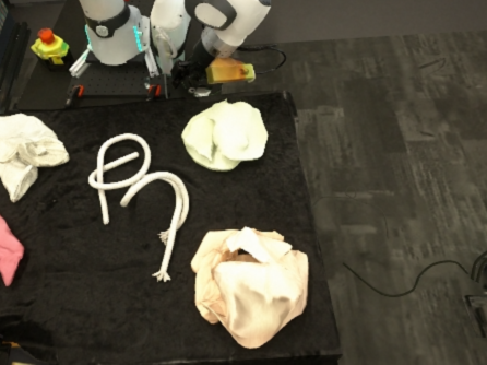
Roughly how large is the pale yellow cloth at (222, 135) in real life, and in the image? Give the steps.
True size ~ 18.2 cm
Endpoints: (186, 151), (261, 120)
Size in the image = sqrt((261 - 186)**2 + (151 - 120)**2) = 81 px
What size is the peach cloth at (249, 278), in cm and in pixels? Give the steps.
True size ~ 19.2 cm
Endpoints: (249, 228), (249, 348)
Size in the image = 348 - 228 = 120 px
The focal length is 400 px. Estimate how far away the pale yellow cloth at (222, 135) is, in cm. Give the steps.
Depth = focal length * true size / size in the image = 400 * 18.2 / 81 = 89.9 cm
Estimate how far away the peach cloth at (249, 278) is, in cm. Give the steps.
Depth = focal length * true size / size in the image = 400 * 19.2 / 120 = 64.0 cm
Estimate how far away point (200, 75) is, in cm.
107.3
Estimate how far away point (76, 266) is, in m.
0.772
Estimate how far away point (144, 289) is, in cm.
73.8
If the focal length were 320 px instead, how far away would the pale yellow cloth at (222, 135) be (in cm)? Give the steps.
Depth = focal length * true size / size in the image = 320 * 18.2 / 81 = 71.9 cm
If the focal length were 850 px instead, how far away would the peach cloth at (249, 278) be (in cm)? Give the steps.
Depth = focal length * true size / size in the image = 850 * 19.2 / 120 = 136.0 cm
